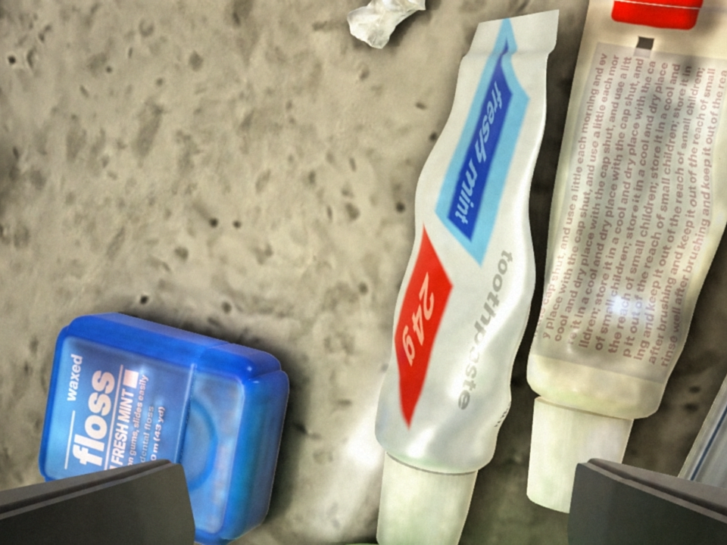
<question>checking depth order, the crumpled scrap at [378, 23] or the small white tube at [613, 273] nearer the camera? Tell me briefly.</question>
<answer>The small white tube is nearer.</answer>
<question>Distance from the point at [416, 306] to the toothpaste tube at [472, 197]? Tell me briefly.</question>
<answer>roughly 2.4 cm</answer>
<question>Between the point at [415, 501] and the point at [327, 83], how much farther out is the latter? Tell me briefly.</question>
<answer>The gap is 2.7 cm.</answer>
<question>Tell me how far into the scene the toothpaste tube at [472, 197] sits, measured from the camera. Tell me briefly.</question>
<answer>Roughly 16.4 cm from the viewpoint.</answer>
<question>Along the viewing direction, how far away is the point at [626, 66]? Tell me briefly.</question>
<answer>16.9 cm, roughly.</answer>
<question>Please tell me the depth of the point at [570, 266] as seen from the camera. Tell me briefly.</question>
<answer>I'd estimate 16.2 cm.</answer>
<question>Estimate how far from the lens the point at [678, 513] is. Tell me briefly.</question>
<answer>6.4 cm, roughly.</answer>
